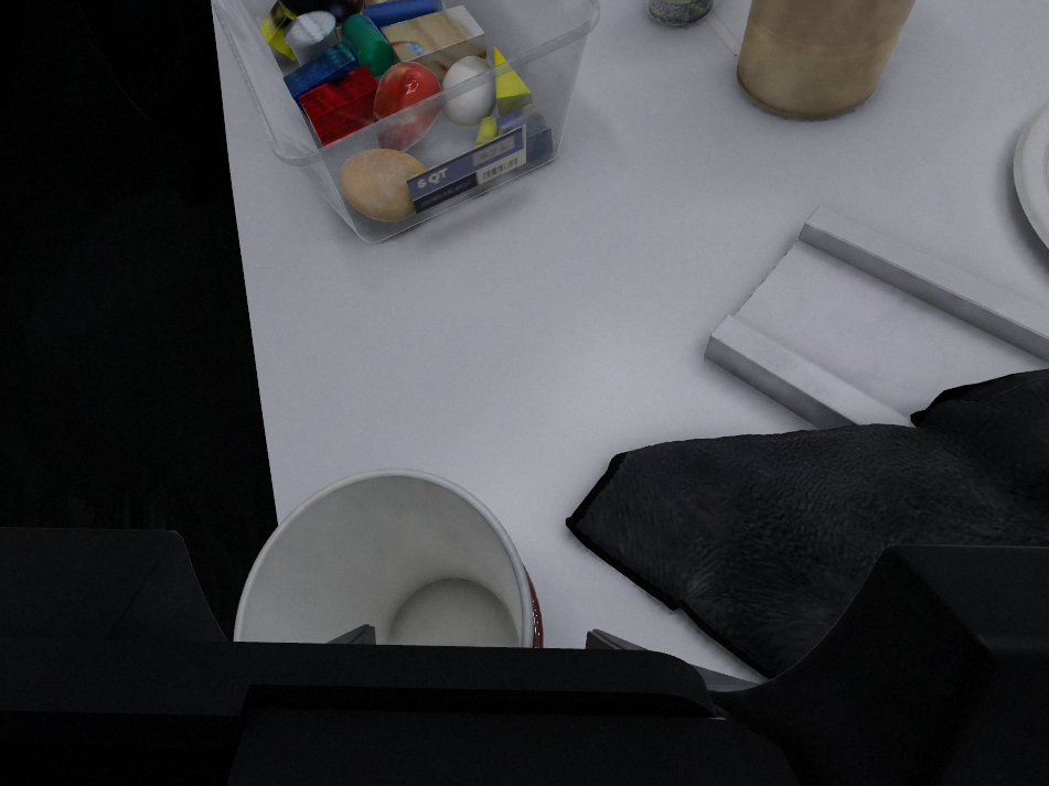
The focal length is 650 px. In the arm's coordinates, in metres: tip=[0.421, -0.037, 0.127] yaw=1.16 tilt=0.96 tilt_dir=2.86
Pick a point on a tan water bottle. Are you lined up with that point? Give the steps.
Tan water bottle: at (805, 40)
Going straight down, the gripper lands at: (517, 664)
Offset right in the image ≈ 0.182 m
Offset up in the image ≈ 0.333 m
Image right, in the arm's axes = (cos(yaw), sin(yaw)) = (cos(1.16), sin(1.16)) = (0.399, 0.917)
Image up, in the arm's axes = (-sin(yaw), cos(yaw)) = (-0.917, 0.399)
Move = offset right × image right + offset up × image up = 0.182 × (0.399, 0.917) + 0.333 × (-0.917, 0.399) = (-0.233, 0.300) m
Goal = tip + move = (0.421, -0.037) + (-0.233, 0.300) = (0.188, 0.263) m
Distance to move = √((-0.233)² + 0.300²) = 0.380 m
Lined up (within 0.02 m)? 0.380 ≥ 0.02, so no
